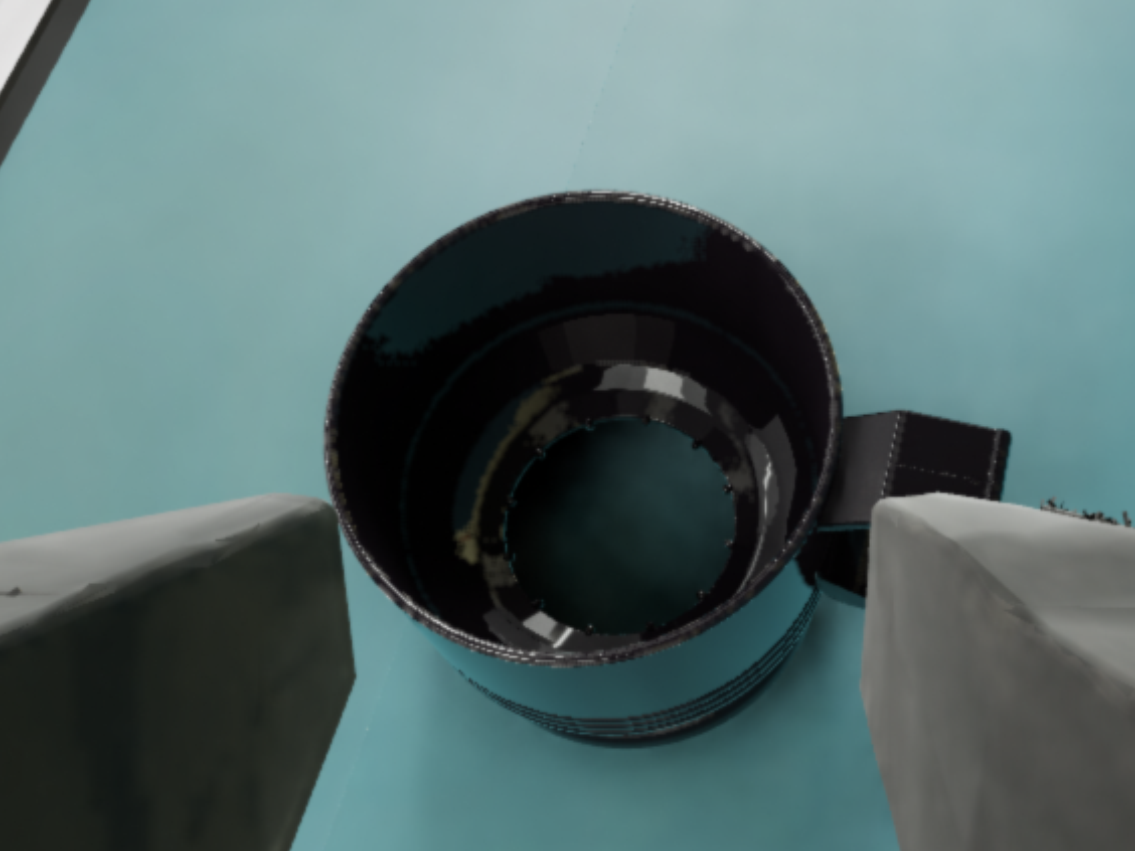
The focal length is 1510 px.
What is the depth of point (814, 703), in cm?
26.0
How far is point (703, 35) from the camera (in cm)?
31.7
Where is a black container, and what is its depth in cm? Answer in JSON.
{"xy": [745, 357], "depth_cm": 25.1}
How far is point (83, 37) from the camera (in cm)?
33.1
